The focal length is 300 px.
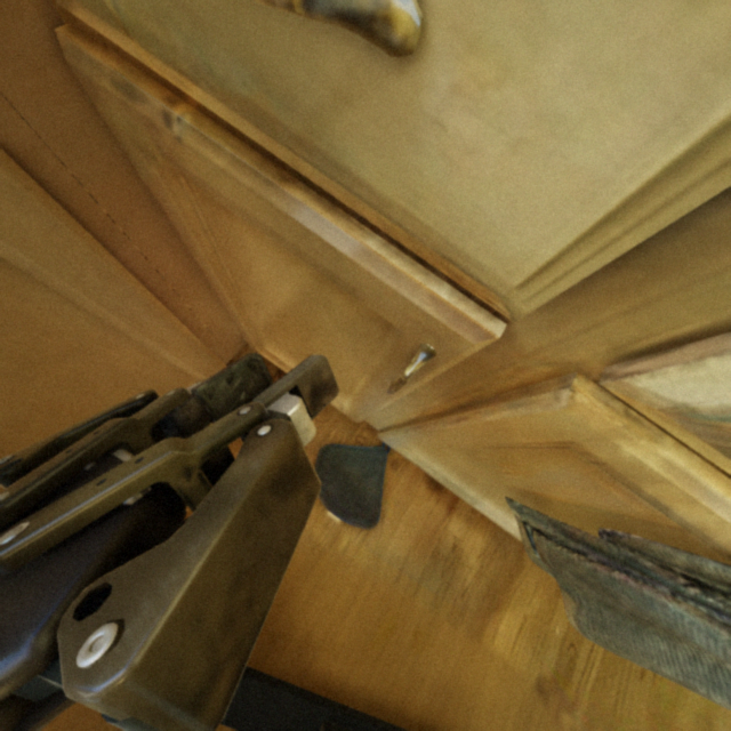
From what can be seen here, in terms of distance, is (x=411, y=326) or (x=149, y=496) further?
(x=411, y=326)

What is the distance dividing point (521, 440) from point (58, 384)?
0.504 metres

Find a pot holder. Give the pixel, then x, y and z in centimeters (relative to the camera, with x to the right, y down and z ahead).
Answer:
(343, 473), at (-5.9, 28.8, 78.7)

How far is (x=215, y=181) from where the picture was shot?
7.93 inches

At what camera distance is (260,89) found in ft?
0.419

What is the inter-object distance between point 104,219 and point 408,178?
327 millimetres

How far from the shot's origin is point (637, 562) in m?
0.247

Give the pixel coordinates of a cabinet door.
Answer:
(279, 240)

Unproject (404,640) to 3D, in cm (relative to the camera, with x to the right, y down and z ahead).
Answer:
(9.6, 67.0, 72.0)

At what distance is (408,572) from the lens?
0.761 metres

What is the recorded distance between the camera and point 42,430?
0.367m

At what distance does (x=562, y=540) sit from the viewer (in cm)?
31.5

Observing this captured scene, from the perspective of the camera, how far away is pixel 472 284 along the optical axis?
0.151 meters

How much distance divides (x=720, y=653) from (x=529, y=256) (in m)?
0.282

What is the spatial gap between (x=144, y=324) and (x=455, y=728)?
1072mm

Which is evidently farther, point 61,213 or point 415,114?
point 61,213

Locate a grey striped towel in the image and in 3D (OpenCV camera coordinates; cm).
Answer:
[642,586], at (21.9, 17.5, 23.3)

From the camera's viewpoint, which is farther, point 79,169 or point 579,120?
point 79,169

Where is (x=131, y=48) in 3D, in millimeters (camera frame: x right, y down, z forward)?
(-125, -170, 158)

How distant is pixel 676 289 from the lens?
0.376ft
